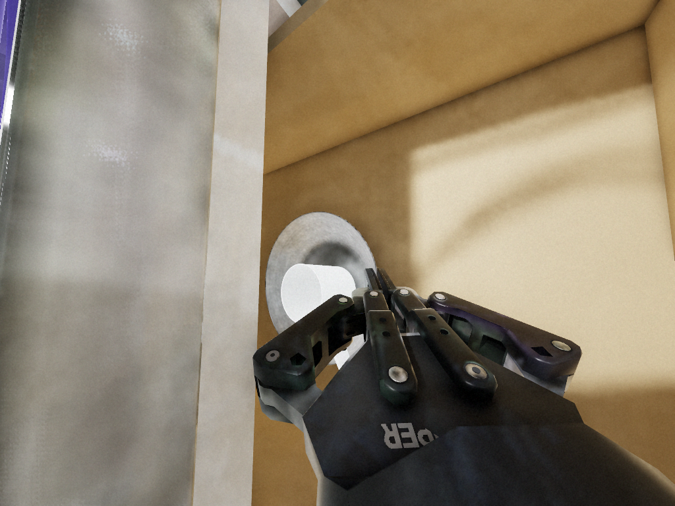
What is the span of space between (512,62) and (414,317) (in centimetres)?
19.2

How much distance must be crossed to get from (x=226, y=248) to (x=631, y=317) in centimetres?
22.3

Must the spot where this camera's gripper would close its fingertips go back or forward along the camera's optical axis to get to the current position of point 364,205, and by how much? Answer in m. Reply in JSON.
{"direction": "forward", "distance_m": 0.055}

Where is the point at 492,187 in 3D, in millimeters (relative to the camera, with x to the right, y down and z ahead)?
(117, -50, 163)

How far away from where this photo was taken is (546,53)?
0.144 metres

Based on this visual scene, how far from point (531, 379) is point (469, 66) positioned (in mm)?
196

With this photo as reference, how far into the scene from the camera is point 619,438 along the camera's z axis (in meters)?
0.121

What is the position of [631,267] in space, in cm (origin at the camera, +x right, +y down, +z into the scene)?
(16.8, 0.8, 12.3)

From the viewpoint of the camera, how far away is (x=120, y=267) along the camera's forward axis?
0.042m

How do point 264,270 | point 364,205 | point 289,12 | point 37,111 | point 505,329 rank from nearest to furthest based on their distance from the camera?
point 37,111 → point 505,329 → point 289,12 → point 364,205 → point 264,270

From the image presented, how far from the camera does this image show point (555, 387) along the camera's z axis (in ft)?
0.252

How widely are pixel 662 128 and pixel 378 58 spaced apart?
16.7 centimetres

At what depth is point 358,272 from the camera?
19.8 cm

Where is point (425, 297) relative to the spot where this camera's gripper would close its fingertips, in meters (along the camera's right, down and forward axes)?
(0.048, 0.018, 0.015)

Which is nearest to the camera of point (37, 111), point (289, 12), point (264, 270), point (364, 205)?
point (37, 111)

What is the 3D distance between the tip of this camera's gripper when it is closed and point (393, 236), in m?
0.056

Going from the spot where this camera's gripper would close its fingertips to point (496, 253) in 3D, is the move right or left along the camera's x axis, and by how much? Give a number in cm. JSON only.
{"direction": "right", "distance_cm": 9.0}

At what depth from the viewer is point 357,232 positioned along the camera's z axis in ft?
0.544

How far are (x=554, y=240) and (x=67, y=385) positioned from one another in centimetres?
21.8

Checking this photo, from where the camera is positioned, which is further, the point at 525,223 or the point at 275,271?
the point at 275,271

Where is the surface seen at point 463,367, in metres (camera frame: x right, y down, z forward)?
(0.041, 0.037, 0.070)

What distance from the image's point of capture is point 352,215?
0.760 ft

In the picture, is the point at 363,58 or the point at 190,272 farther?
the point at 363,58

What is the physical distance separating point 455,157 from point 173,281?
0.206 meters

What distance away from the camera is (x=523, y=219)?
0.497 ft

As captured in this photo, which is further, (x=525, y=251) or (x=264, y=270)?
(x=264, y=270)

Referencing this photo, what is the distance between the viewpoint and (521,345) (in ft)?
0.278
